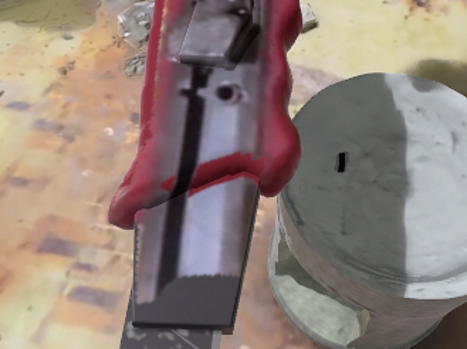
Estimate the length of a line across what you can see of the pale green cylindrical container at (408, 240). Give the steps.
True size ≈ 7.8 cm
Edges: (302, 107), (459, 305)
Size in pixels = √((459 − 302)² + (305 − 107)²) = 253 px
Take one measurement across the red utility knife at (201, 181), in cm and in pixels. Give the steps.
True size ≈ 3.0 cm
Edges: (130, 167), (275, 196)
Size in pixels = √((275 − 130)² + (196 − 167)²) = 148 px
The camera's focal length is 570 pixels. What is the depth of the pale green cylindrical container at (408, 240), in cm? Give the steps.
Distance from the camera = focal length × true size ÷ size in pixels = 570 × 7.8 ÷ 253 = 17.6 cm
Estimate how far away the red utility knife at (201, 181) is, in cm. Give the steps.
Distance from the camera = focal length × true size ÷ size in pixels = 570 × 3.0 ÷ 148 = 11.6 cm
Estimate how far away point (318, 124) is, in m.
0.188
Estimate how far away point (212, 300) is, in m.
0.105
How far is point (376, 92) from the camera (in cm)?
19.4
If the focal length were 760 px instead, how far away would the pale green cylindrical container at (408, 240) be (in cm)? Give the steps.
Distance from the camera = focal length × true size ÷ size in pixels = 760 × 7.8 ÷ 253 = 23.4 cm
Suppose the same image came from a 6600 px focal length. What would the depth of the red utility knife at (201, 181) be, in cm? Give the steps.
Distance from the camera = focal length × true size ÷ size in pixels = 6600 × 3.0 ÷ 148 = 133.8 cm
